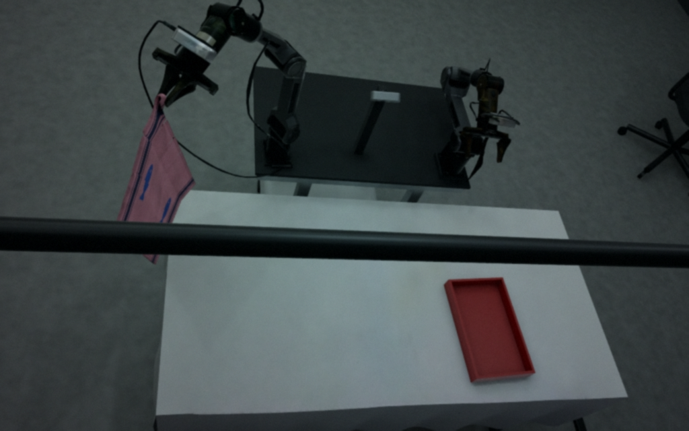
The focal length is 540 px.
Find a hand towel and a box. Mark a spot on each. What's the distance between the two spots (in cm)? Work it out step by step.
Hand towel: pixel (154, 192), depth ≈ 124.1 cm
Box: pixel (485, 351), depth ≈ 161.8 cm
Gap across the image ≈ 97.6 cm
Depth gap = 161.8 - 124.1 = 37.7 cm
Straight-line distance = sqrt(gap across the image^2 + depth gap^2) = sqrt(97.6^2 + 37.7^2) = 104.6 cm
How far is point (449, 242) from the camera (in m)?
0.450
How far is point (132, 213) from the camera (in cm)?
111.5
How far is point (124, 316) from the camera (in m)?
2.150
